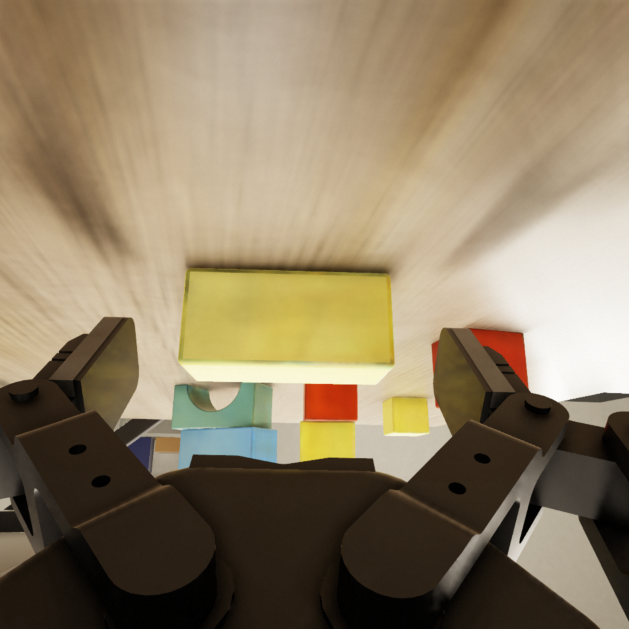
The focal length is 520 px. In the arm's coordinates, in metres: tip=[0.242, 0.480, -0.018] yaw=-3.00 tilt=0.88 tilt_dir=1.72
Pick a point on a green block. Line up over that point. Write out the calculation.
Green block: pixel (257, 402)
Spot straight below the gripper: (290, 276)
Offset right in the image ≈ -0.022 m
Offset up in the image ≈ -0.195 m
Image right, in the arm's axes = (cos(yaw), sin(yaw)) = (cos(-3.00), sin(-3.00)) = (-0.990, -0.141)
Image up, in the arm's axes = (-sin(yaw), cos(yaw)) = (0.141, -0.990)
Move = offset right × image right + offset up × image up = -0.022 × (-0.990, -0.141) + (-0.195) × (0.141, -0.990) = (-0.006, 0.196) m
Goal = tip + move = (0.242, 0.480) + (-0.006, 0.196) = (0.236, 0.676) m
Length of the move = √((-0.006)² + 0.196²) = 0.196 m
Lined up before the move (within 0.02 m)? 0.196 ≥ 0.02, so no
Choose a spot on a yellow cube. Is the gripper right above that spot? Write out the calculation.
Yellow cube: pixel (397, 408)
Spot straight below the gripper: (290, 276)
Offset right in the image ≈ 0.083 m
Offset up in the image ≈ -0.254 m
Image right, in the arm's axes = (cos(yaw), sin(yaw)) = (cos(-3.00), sin(-3.00)) = (-0.990, -0.141)
Image up, in the arm's axes = (-sin(yaw), cos(yaw)) = (0.141, -0.990)
Move = offset right × image right + offset up × image up = 0.083 × (-0.990, -0.141) + (-0.254) × (0.141, -0.990) = (-0.118, 0.240) m
Goal = tip + move = (0.242, 0.480) + (-0.118, 0.240) = (0.124, 0.720) m
Length of the move = √((-0.118)² + 0.240²) = 0.267 m
Lined up (within 0.02 m)? 0.267 ≥ 0.02, so no
